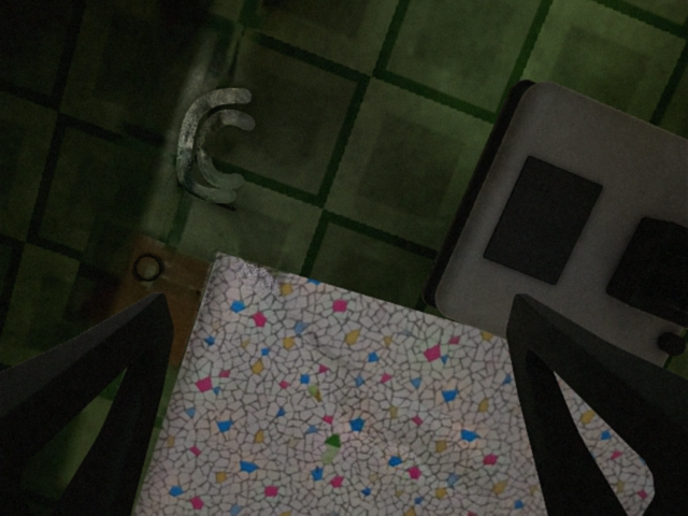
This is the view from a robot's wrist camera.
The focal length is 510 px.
Pixel x=608, y=421 is how far from the camera, in cm? Reply in plain English. Pixel x=608, y=421 appears at a camera distance of 8.7 centimetres.
What distance separates pixel x=629, y=400 from pixel x=201, y=281, in cm? Reply in plain English. The estimated distance from pixel x=201, y=281 to pixel x=629, y=400 is 111.5 centimetres.
camera to pixel x=622, y=398 longer than camera to pixel x=201, y=281? no
Would you say pixel x=488, y=220 or pixel x=106, y=287 is farther from the camera? Reply in plain English. Comparing pixel x=106, y=287 and pixel x=488, y=220, the more distant object is pixel x=106, y=287.
pixel x=133, y=489 or pixel x=629, y=400 nearer to camera
Reply in plain English. Looking at pixel x=133, y=489 and pixel x=629, y=400, what sits nearer the lens is pixel x=629, y=400.
Give the 3D distance separating pixel x=608, y=421 and pixel x=106, y=287. (Unit: cm) Reply in plain English. In the real scene, pixel x=608, y=421 and pixel x=106, y=287 are separated by 119.5 centimetres, point to point.
